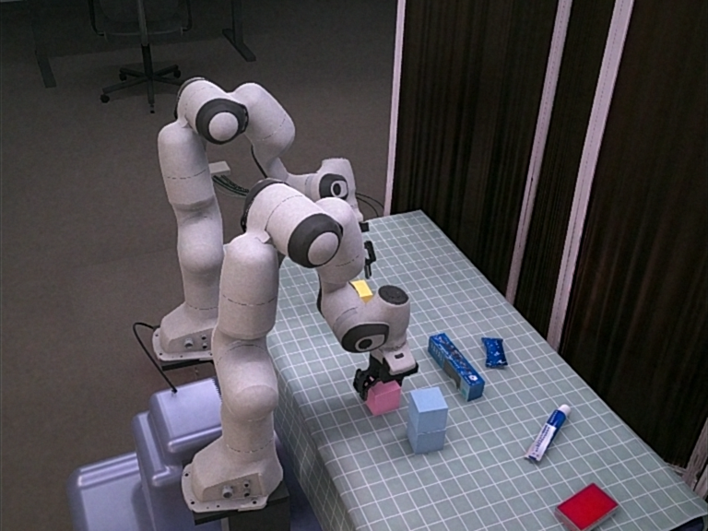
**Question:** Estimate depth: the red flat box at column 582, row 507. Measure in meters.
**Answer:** The camera is separated from the red flat box at column 582, row 507 by 1.74 m.

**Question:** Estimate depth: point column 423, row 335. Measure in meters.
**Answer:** The camera is separated from point column 423, row 335 by 2.23 m.

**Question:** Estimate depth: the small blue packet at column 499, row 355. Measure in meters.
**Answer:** The camera is separated from the small blue packet at column 499, row 355 by 2.13 m.

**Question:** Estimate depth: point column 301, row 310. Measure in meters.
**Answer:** The camera is separated from point column 301, row 310 by 2.30 m.

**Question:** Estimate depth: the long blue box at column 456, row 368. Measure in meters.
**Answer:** The camera is separated from the long blue box at column 456, row 368 by 2.04 m.

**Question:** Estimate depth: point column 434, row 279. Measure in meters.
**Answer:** The camera is separated from point column 434, row 279 by 2.44 m.

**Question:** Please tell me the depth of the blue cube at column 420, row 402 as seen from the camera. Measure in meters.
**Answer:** From the viewpoint of this photo, the blue cube at column 420, row 402 is 1.82 m away.

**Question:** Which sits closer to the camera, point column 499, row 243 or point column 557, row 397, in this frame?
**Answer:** Between point column 499, row 243 and point column 557, row 397, the one more in the foreground is point column 557, row 397.

